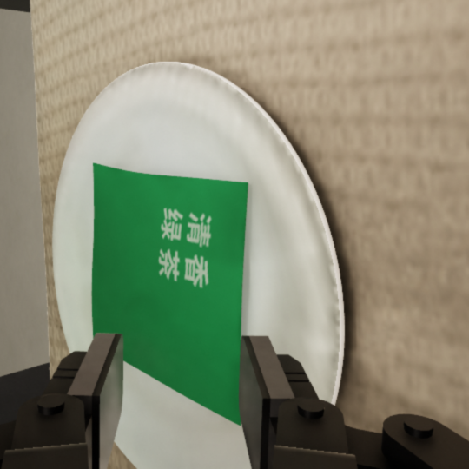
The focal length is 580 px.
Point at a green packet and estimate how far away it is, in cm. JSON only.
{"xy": [163, 258], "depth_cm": 21.9}
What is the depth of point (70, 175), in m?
0.274
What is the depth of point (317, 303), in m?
0.170
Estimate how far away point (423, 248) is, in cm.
15.2
